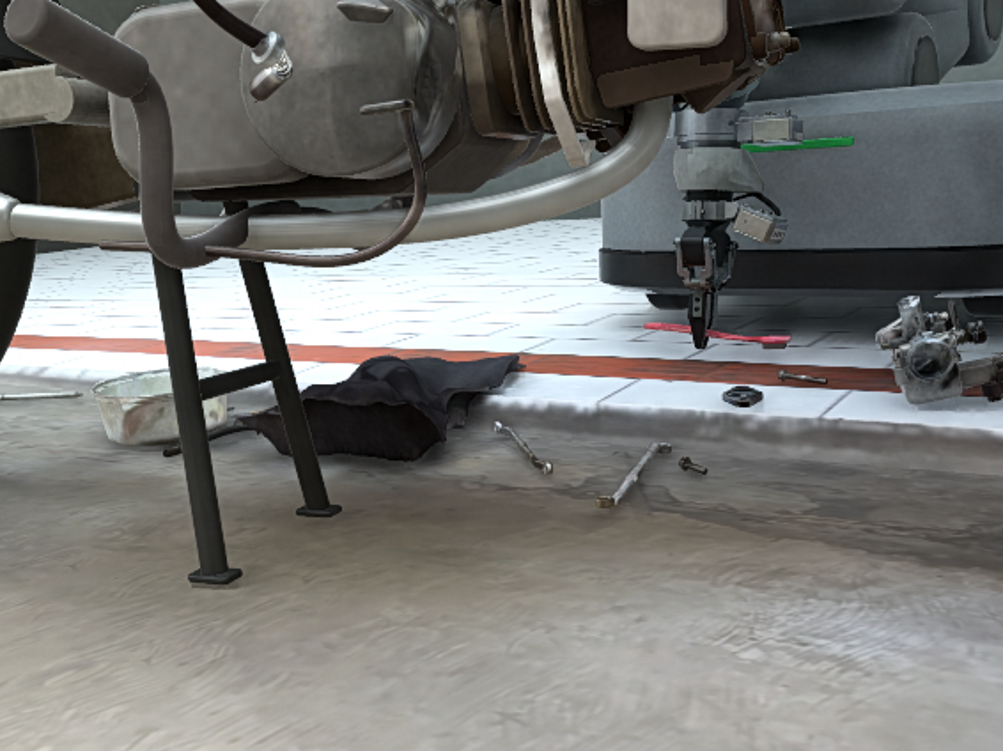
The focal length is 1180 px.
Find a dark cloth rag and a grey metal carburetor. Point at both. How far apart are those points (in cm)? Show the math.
Dark cloth rag: at (433, 401), depth: about 121.2 cm
Grey metal carburetor: at (929, 372), depth: about 100.2 cm
Gap in the image plane: about 40.7 cm
Depth gap = 121.2 - 100.2 = 21.0 cm
Distance = sqrt(gap in the image plane^2 + depth gap^2) = sqrt(40.7^2 + 21.0^2) = 45.8 cm
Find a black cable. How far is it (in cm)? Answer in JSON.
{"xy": [229, 25], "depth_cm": 59.6}
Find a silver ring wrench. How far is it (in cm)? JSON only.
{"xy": [642, 464], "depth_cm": 102.5}
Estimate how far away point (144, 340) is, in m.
1.79
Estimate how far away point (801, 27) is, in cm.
145.2
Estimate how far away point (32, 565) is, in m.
0.91
